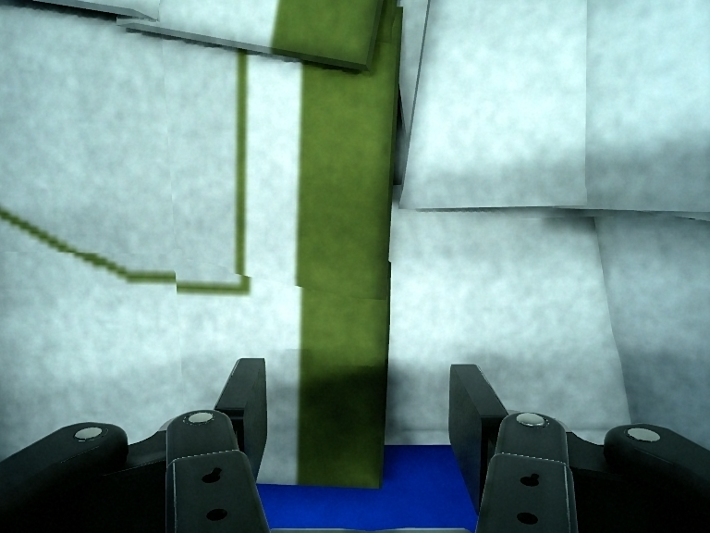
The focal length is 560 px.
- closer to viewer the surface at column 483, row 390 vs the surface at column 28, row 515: surface at column 28, row 515
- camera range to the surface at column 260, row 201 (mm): 164
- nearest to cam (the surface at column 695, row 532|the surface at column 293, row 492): surface at column 695, row 532
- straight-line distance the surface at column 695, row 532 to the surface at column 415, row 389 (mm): 90
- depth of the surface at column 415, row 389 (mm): 175
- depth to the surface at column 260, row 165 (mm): 162
